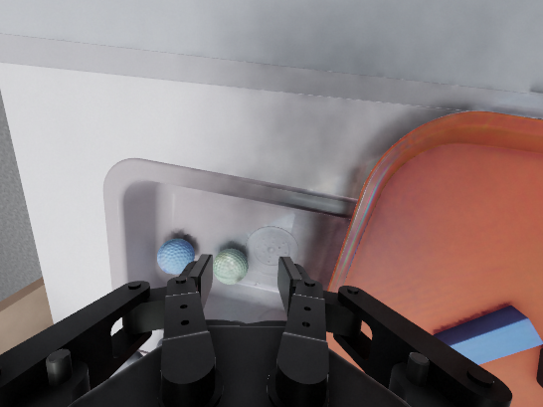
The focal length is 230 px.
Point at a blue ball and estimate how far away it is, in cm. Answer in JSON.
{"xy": [168, 254], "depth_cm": 24.6}
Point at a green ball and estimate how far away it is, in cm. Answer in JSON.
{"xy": [230, 273], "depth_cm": 24.1}
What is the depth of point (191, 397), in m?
0.048
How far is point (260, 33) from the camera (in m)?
0.149
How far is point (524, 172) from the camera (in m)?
0.148
